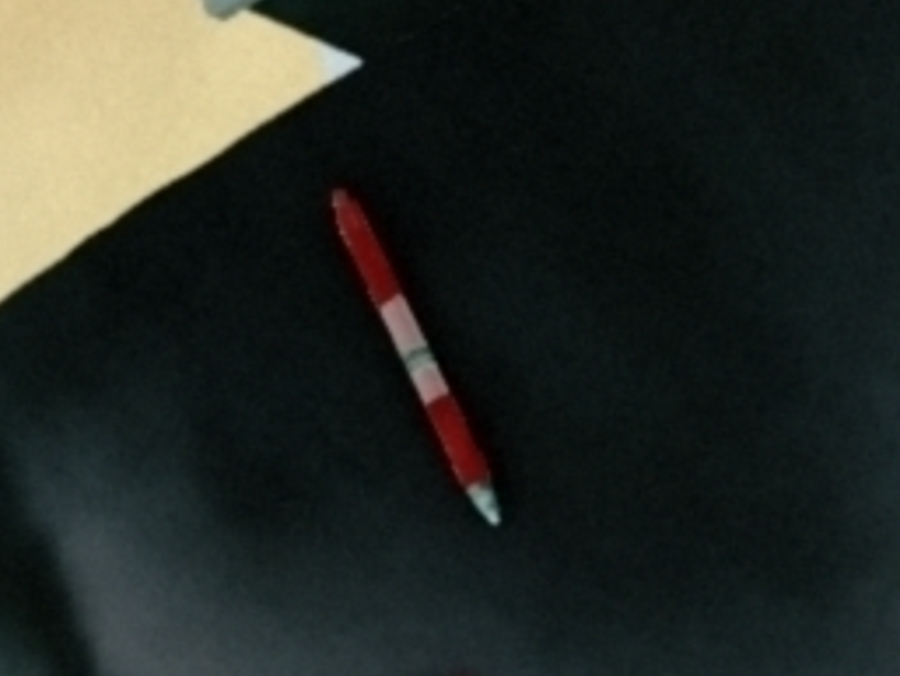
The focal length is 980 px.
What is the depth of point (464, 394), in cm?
36.8
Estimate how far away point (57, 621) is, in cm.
50.1
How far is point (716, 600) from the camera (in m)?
0.320
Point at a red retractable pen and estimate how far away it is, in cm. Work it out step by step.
Position in the image: (376, 264)
Edges: (336, 192), (496, 520)
Size in the image = √((496 − 336)² + (520 − 192)²) = 365 px
True size ≈ 14.4 cm
Depth = focal length × true size ÷ size in the image = 980 × 14.4 ÷ 365 = 38.7 cm
